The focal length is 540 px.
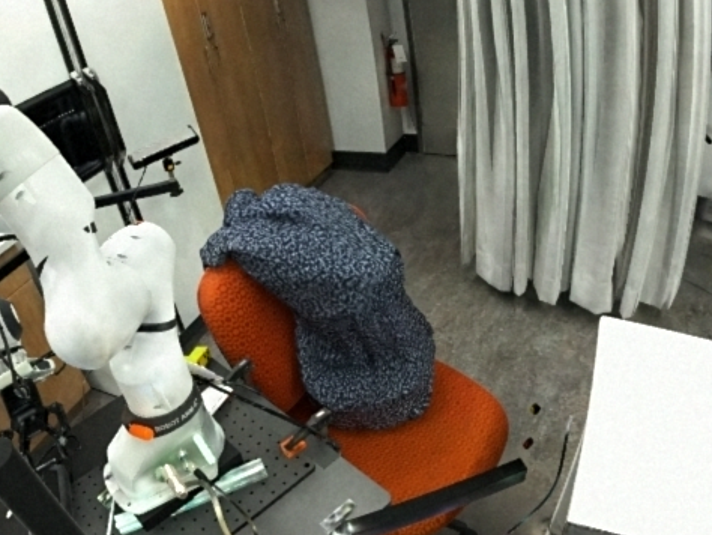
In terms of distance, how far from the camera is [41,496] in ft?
0.968

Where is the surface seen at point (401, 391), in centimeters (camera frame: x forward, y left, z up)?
(120.0, -10.7, -27.7)

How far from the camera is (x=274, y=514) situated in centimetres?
78.7

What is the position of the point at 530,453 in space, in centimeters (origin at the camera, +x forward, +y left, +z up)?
(171.0, -61.7, -60.3)

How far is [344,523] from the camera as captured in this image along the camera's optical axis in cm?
47.9

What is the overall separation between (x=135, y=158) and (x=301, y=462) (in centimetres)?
76.0

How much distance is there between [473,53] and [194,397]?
1782mm

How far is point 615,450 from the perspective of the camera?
2.581 ft

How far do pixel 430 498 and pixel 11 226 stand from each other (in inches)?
22.95

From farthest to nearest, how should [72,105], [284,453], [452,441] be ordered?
[72,105]
[452,441]
[284,453]

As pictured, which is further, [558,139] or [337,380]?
[558,139]

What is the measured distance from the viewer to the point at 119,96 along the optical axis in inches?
70.36

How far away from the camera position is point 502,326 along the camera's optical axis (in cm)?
228.0

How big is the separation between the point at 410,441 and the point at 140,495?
0.675 m

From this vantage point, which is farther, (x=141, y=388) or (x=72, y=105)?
(x=72, y=105)

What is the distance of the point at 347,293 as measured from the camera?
42.97 inches

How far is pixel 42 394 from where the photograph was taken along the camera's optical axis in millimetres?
1770
